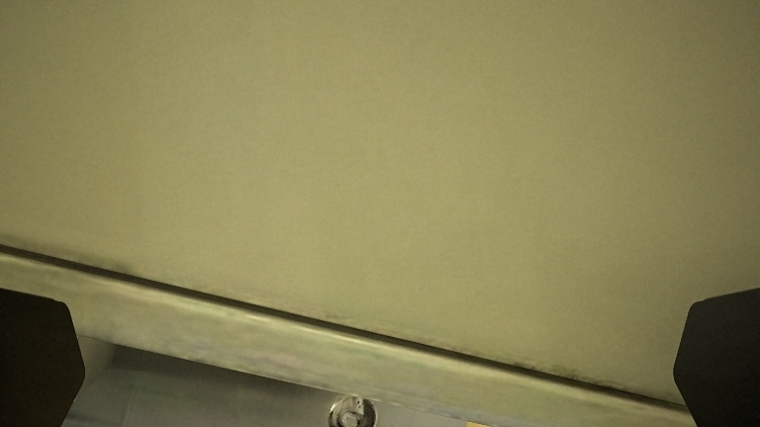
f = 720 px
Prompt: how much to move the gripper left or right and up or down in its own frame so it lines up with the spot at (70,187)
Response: left by 6.4 cm, down by 1.3 cm

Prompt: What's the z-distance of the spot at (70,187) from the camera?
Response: 14.8 cm

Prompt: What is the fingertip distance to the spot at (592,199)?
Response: 8.6 cm

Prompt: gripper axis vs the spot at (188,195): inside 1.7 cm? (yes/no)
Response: no

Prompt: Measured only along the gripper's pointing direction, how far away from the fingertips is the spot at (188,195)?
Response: 6.4 cm

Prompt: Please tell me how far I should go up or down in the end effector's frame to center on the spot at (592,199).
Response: down by 1.9 cm

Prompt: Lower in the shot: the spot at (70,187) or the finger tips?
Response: the finger tips

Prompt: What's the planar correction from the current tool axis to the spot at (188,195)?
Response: left by 4.0 cm, down by 1.6 cm

